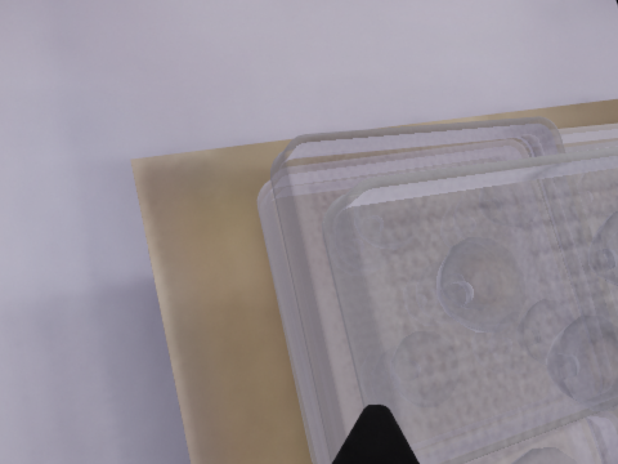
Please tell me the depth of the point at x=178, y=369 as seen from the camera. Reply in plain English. Along the camera's viewing axis, the point at x=178, y=369 is 0.182 m out.
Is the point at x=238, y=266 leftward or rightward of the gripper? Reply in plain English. Relative to the gripper, the point at x=238, y=266 is on the left.
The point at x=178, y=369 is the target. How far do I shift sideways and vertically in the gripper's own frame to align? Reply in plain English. In the gripper's frame, pointing the fingers straight at the point at x=178, y=369 calls for a shift of 0.065 m left and 0.031 m down.
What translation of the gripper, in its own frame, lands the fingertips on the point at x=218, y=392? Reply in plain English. The TCP reaches the point at x=218, y=392 after a tool-frame translation of 0.052 m left, 0.039 m down and 0.063 m forward.
